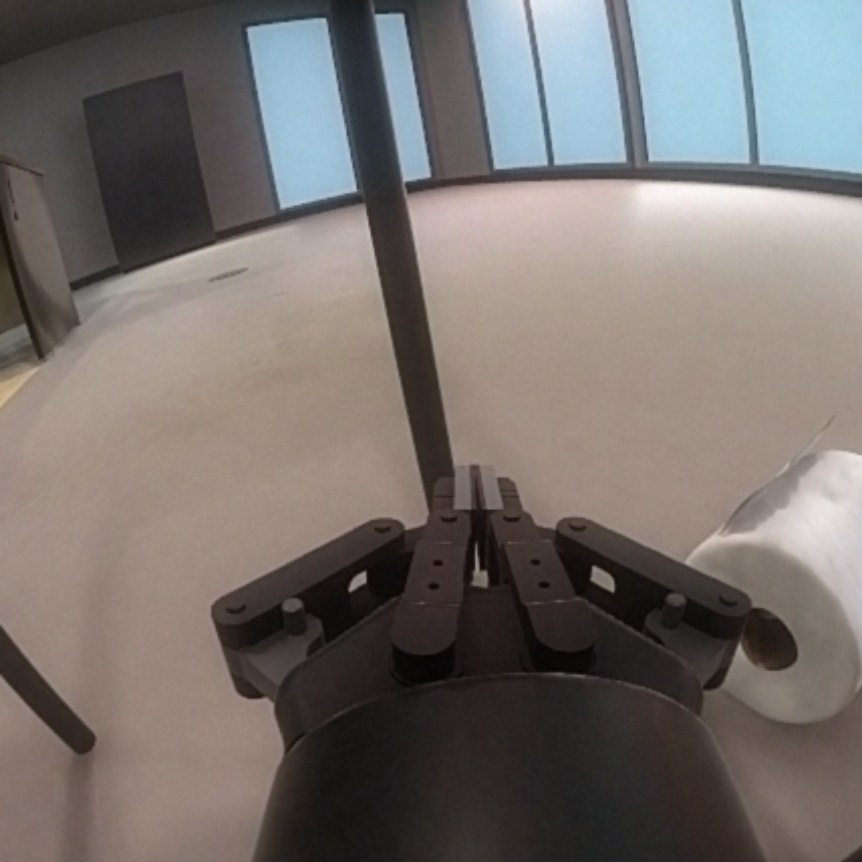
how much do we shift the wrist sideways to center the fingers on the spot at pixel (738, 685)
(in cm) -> right by 15.0
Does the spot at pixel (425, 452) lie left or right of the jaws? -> left
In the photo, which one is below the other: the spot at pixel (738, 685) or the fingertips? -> the spot at pixel (738, 685)
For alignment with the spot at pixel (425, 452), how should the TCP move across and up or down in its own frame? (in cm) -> left by 2.3, then down by 3.4
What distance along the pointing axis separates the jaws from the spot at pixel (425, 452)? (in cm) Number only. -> 12.4
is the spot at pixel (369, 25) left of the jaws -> yes
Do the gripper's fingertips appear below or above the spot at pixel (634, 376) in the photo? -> below
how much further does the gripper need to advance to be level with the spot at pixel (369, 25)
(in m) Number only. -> 0.093
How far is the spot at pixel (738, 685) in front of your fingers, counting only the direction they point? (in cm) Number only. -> 1.3
